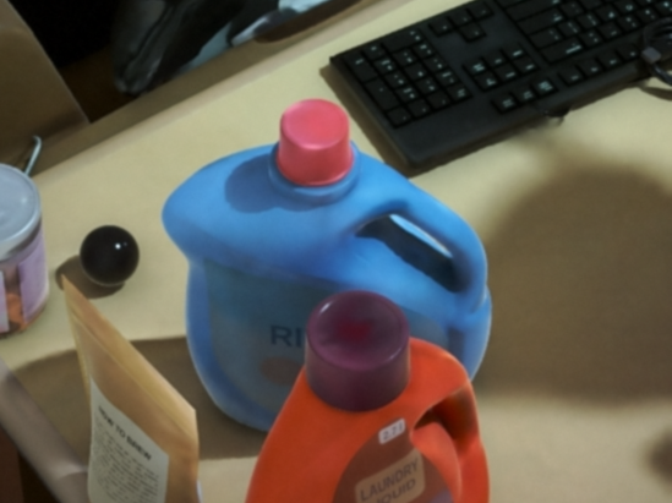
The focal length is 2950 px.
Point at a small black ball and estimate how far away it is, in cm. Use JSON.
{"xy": [100, 258], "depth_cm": 233.3}
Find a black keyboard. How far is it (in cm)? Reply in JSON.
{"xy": [511, 77], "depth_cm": 248.4}
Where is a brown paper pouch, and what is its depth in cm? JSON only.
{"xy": [153, 420], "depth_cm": 207.2}
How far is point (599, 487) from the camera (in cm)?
222.7
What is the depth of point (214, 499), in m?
2.224
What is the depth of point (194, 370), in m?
2.308
